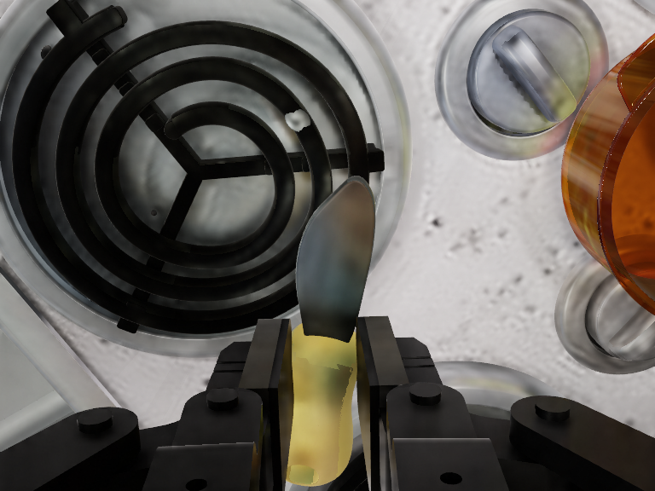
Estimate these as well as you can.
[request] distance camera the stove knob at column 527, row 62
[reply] 20.5 cm.
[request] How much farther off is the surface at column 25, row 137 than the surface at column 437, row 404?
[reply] 9.3 cm.
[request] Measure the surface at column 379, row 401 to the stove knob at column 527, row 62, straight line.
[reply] 12.5 cm.
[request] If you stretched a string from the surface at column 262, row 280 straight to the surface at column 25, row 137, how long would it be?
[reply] 7.9 cm.
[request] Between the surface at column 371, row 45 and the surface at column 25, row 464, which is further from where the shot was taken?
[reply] The surface at column 371, row 45.
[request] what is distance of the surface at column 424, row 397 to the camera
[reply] 10.9 cm.
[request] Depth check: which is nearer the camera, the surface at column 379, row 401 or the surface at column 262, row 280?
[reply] The surface at column 379, row 401.
